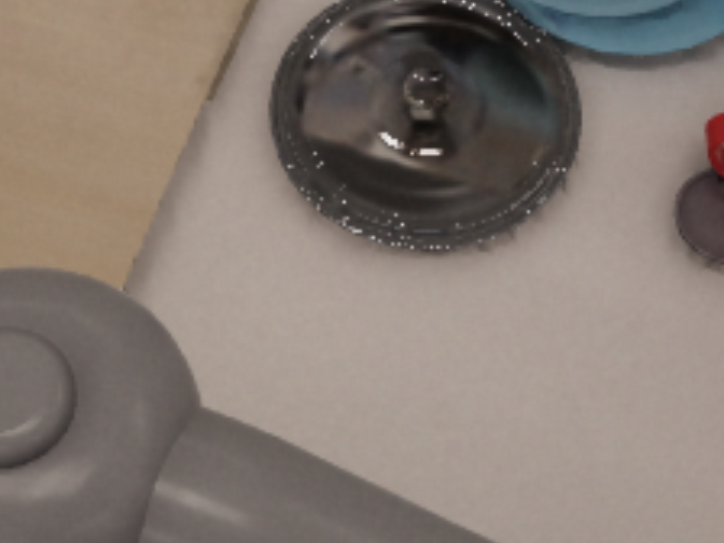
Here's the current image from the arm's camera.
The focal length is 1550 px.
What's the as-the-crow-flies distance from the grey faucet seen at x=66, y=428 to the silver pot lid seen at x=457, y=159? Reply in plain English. The estimated distance from the silver pot lid seen at x=457, y=159 to the grey faucet seen at x=66, y=428 is 348 millimeters.
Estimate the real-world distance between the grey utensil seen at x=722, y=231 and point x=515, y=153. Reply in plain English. Between the grey utensil seen at x=722, y=231 and point x=515, y=153, the distance is 66 millimeters.
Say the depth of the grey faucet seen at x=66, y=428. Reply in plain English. Seen from the camera, the grey faucet seen at x=66, y=428 lies at a depth of 130 millimeters.
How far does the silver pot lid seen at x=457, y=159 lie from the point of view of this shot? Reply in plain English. The camera is separated from the silver pot lid seen at x=457, y=159 by 471 millimeters.
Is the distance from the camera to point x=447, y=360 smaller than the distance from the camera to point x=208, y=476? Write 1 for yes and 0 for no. 0
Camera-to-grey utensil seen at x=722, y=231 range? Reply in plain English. The distance between the lens and the grey utensil seen at x=722, y=231 is 470 millimeters.
